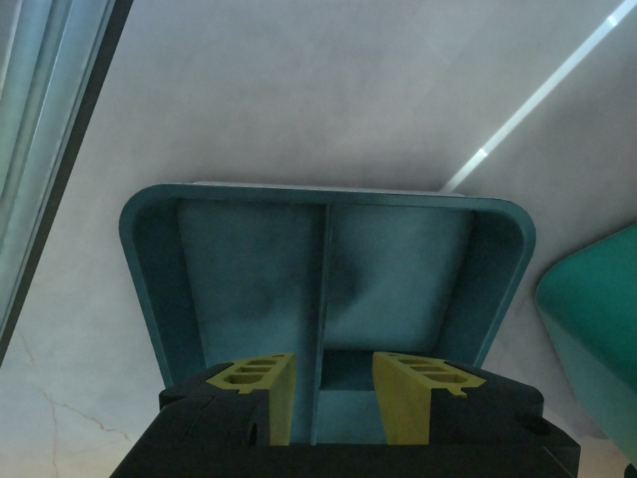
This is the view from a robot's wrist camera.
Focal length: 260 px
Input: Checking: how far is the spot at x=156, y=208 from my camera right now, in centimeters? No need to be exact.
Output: Roughly 10 cm.
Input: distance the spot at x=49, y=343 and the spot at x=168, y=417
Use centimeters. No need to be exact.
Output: They're about 18 cm apart.
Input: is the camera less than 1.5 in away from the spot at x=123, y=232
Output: No
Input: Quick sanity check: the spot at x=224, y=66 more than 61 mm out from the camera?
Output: Yes
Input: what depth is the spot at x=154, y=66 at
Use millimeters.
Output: Maybe 99 mm.
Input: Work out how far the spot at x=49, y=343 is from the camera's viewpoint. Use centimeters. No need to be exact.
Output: I'd estimate 16 cm.
